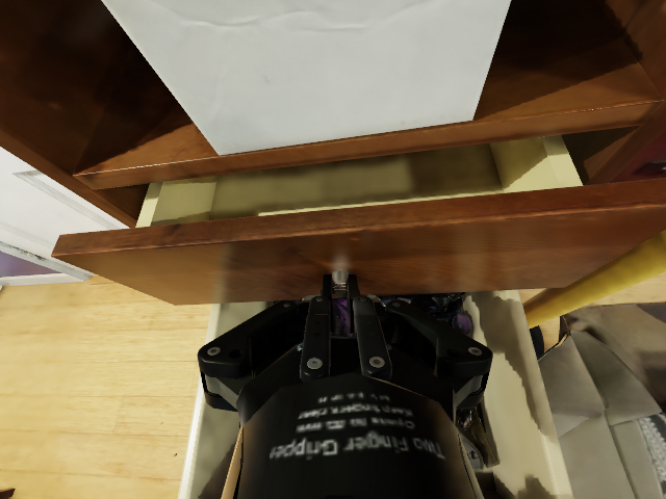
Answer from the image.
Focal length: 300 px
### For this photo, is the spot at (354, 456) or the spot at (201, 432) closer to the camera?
The spot at (354, 456).

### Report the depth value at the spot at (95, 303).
About 147.7 centimetres.

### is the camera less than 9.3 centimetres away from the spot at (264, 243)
Nope.

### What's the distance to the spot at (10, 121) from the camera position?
About 16.4 centimetres.

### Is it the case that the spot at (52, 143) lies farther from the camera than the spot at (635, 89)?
Yep.

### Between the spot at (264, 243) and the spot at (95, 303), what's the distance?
About 176.0 centimetres.

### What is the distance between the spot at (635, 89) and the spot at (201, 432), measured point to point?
About 37.8 centimetres.

